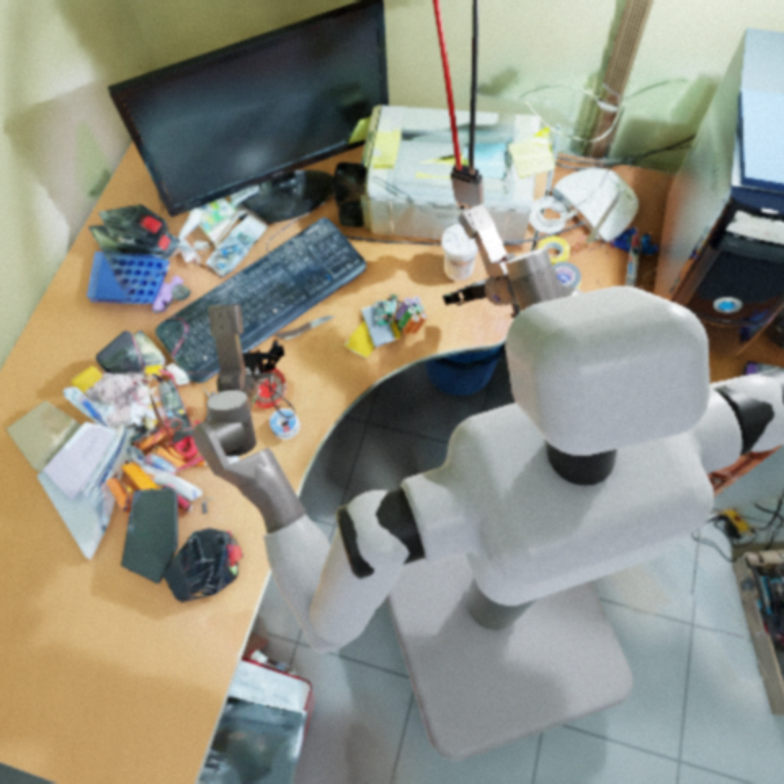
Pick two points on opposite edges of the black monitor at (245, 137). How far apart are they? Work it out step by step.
Actual span ≈ 52.3 cm
Edges: (148, 171), (388, 89)
Span in pixels = √((388 - 148)² + (171 - 89)²) = 254 px
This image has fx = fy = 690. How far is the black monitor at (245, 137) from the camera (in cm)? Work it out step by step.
Depth = focal length · actual span / span in pixels = 690 · 52.3 / 254 = 142.1 cm
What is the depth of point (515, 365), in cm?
63.3
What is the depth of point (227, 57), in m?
1.237
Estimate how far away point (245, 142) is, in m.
1.413
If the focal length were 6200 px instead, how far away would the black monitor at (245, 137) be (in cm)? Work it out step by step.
Depth = focal length · actual span / span in pixels = 6200 · 52.3 / 254 = 1276.6 cm
